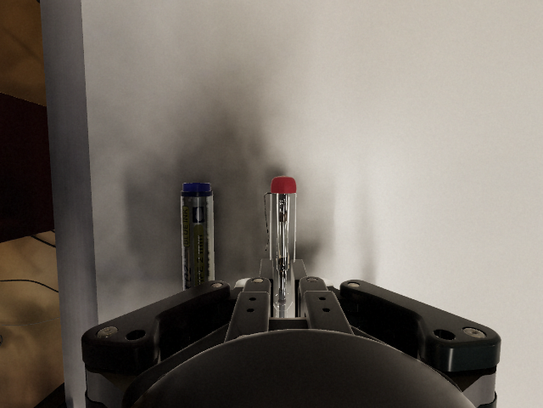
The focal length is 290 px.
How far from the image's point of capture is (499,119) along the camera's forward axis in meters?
0.18

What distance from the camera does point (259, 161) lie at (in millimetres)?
185

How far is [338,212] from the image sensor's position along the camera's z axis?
18.8cm

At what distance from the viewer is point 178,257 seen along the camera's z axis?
0.19 metres

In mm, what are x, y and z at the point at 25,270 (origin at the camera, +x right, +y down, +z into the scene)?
(-788, 214, 936)

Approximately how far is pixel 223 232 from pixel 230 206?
0.057 ft

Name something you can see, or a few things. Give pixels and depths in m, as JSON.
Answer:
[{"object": "small clear screwdriver", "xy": [279, 240], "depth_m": 0.166}]

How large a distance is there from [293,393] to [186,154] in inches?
6.70

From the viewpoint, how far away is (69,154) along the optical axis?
0.618 feet

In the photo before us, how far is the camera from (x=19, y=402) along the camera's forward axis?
978 millimetres

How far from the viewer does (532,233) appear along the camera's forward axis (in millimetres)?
190

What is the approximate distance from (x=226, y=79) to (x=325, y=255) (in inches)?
5.02

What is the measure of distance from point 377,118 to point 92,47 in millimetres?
181

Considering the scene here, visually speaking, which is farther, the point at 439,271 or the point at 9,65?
the point at 9,65

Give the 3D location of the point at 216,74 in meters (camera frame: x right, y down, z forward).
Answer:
(-0.034, -0.080, 0.180)

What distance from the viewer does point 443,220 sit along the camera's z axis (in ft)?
0.62

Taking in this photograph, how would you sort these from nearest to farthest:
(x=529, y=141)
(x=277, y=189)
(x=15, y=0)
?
(x=277, y=189) < (x=529, y=141) < (x=15, y=0)
